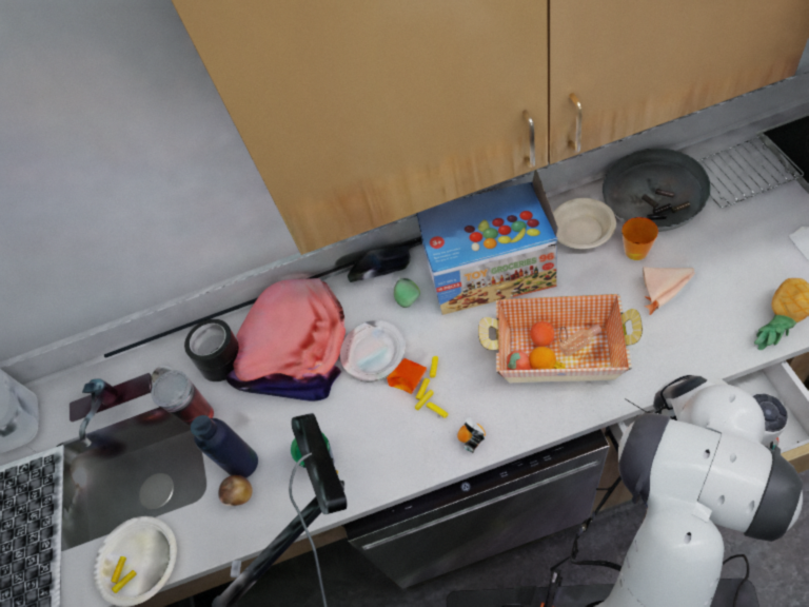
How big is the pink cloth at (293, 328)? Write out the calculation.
Physical span ≈ 25.7 cm
Edges: (238, 331), (344, 327)
Span in pixels = √((344 - 238)² + (331 - 327)²) = 106 px
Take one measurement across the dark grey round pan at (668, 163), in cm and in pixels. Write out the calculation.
Physical span ≈ 24.6 cm
Edges: (605, 176), (707, 200)
Span in pixels = √((707 - 605)² + (200 - 176)²) = 105 px
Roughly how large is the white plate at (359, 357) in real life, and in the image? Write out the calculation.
Physical span ≈ 16.0 cm
Edges: (348, 374), (396, 326)
Span in pixels = √((396 - 348)² + (374 - 326)²) = 68 px
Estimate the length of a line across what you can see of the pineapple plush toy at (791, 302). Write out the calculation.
Physical span ≈ 14.9 cm
Edges: (774, 344), (802, 278)
Span in pixels = √((802 - 774)² + (344 - 278)²) = 72 px
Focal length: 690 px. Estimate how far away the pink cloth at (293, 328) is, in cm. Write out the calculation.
Distance from the camera = focal length · physical span / span in pixels = 690 · 25.7 / 106 = 167.3 cm
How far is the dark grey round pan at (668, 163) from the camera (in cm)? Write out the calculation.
Distance from the camera = focal length · physical span / span in pixels = 690 · 24.6 / 105 = 161.7 cm
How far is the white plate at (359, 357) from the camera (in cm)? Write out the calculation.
Distance from the camera = focal length · physical span / span in pixels = 690 · 16.0 / 68 = 162.4 cm
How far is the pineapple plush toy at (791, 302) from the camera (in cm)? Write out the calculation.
Distance from the camera = focal length · physical span / span in pixels = 690 · 14.9 / 72 = 142.8 cm
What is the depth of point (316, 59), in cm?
88.5
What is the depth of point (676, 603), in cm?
82.0
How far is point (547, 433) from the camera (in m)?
1.445
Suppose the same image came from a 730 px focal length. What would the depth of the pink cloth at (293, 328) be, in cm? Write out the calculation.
Distance from the camera = focal length · physical span / span in pixels = 730 · 25.7 / 106 = 177.0 cm
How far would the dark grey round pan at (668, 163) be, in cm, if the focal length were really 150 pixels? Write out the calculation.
Distance from the camera = focal length · physical span / span in pixels = 150 · 24.6 / 105 = 35.1 cm
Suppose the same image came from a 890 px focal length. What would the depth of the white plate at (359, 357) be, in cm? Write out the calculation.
Distance from the camera = focal length · physical span / span in pixels = 890 · 16.0 / 68 = 209.4 cm
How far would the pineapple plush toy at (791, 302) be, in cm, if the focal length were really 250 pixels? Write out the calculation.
Distance from the camera = focal length · physical span / span in pixels = 250 · 14.9 / 72 = 51.7 cm
